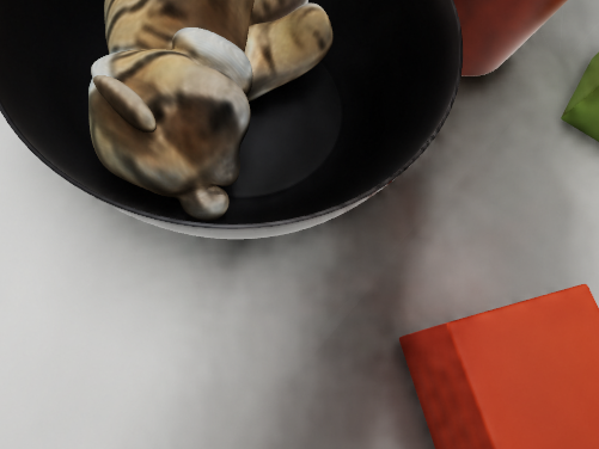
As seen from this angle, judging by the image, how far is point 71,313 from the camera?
0.602ft

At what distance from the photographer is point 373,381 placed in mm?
185

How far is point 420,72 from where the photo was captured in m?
0.189

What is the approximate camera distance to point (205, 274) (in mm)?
193

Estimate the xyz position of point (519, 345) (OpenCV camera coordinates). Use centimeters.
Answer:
(7.0, 3.8, 14.1)

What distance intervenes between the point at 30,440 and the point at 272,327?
3.72 inches

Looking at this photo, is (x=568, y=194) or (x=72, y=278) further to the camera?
(x=568, y=194)

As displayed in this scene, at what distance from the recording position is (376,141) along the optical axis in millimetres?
198

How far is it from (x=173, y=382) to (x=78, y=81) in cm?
13.2

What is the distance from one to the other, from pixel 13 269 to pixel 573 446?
210 millimetres

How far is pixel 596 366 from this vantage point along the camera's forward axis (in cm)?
14.1

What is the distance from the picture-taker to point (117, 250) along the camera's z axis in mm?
193

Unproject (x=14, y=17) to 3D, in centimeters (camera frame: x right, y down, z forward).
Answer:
(-10.5, -7.7, 16.3)

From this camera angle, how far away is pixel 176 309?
188mm

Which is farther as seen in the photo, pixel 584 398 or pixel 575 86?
pixel 575 86

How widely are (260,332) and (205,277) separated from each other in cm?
3.3

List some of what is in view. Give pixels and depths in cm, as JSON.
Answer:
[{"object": "red cube", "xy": [538, 432], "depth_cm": 13.3}, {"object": "plush tiger", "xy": [157, 98], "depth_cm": 14.5}]

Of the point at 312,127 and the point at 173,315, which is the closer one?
the point at 173,315
